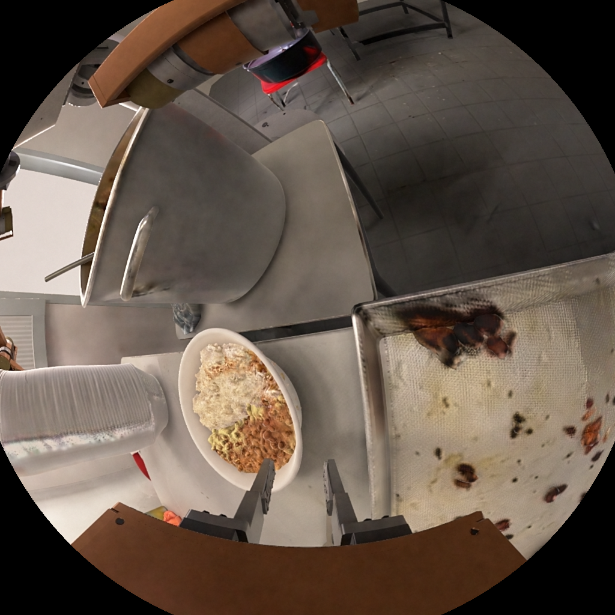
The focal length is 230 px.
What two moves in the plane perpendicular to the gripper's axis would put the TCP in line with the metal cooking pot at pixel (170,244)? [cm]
left 16.0, then up 18.7
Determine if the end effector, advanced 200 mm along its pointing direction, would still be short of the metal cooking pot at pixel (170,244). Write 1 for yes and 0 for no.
0
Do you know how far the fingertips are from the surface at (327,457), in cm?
8.6
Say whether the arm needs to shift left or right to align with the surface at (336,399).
right
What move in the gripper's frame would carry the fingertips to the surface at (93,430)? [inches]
left 12.5, then down 3.0, then forward 3.1
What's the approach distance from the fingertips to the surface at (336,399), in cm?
6.8
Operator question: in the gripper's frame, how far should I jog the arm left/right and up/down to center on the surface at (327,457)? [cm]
right 2.5, then down 4.1
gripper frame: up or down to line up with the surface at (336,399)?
up
